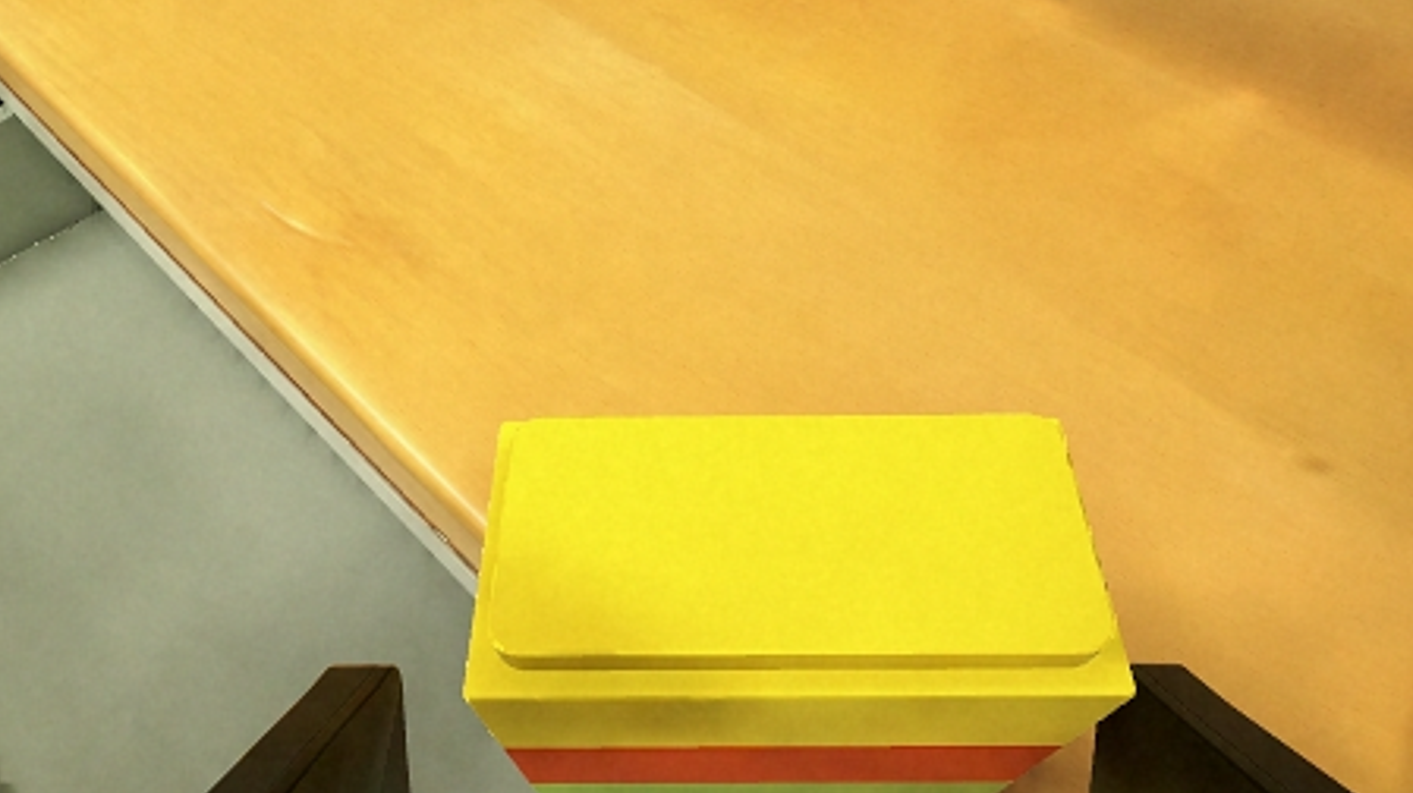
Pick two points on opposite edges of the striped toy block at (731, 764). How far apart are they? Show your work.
Physical size ≈ 6.3 cm
Edge pixels: (512, 764), (1038, 764)
Size in the image = 1038 - 512 = 526 px
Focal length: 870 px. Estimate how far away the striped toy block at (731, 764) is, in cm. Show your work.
Depth = focal length · physical size / size in the image = 870 · 6.3 / 526 = 10.4 cm
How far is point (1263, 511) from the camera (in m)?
0.158
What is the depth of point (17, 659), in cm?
30.5
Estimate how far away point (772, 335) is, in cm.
18.1
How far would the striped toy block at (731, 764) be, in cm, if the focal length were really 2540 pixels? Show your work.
Depth = focal length · physical size / size in the image = 2540 · 6.3 / 526 = 30.4 cm
